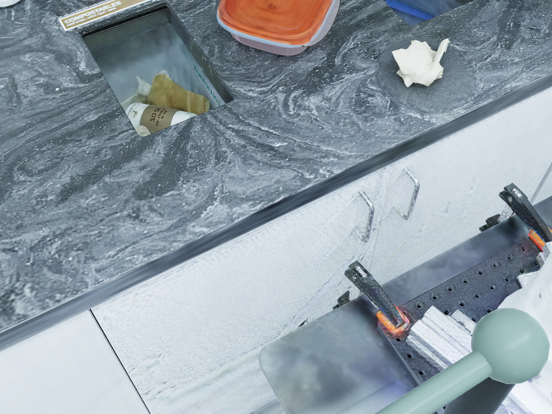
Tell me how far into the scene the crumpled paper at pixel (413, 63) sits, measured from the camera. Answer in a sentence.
I'd estimate 92.4 centimeters.
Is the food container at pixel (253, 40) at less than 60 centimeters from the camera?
No
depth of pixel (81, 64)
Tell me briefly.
Approximately 97.0 centimeters.
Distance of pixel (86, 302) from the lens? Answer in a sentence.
Pixel (86, 302) sits about 78.8 centimeters away.
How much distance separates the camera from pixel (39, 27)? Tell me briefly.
Approximately 101.4 centimeters.
